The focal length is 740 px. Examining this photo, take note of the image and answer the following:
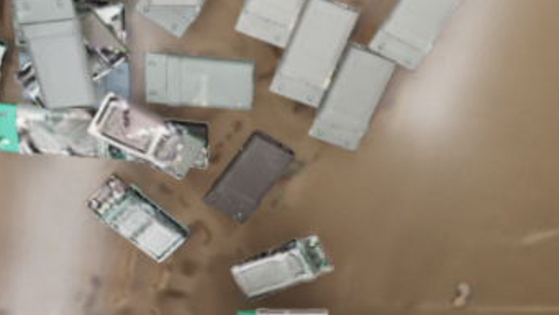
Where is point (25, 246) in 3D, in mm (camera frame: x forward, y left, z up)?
(133, 45, -16)

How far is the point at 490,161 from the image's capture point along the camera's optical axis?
122 mm

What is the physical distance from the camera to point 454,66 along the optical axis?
11.4 centimetres

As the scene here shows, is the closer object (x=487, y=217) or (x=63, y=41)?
(x=63, y=41)

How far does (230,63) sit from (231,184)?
0.02m

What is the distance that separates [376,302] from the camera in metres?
0.14

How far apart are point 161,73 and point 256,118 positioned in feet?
0.06

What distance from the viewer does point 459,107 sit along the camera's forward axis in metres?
0.12

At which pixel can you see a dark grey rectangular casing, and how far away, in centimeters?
[249, 171], 12.0 centimeters

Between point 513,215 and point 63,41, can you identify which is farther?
point 513,215

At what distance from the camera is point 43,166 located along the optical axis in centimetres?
12.6

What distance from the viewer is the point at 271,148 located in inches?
4.64

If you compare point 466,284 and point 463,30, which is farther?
point 466,284

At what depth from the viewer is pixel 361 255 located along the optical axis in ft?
0.43

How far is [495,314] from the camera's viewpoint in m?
0.14

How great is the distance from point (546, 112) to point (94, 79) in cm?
7.1

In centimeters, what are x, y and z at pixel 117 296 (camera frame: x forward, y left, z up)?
(13.8, 3.0, -2.5)

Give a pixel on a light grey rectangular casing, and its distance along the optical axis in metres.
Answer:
(317, 36), 0.109 metres
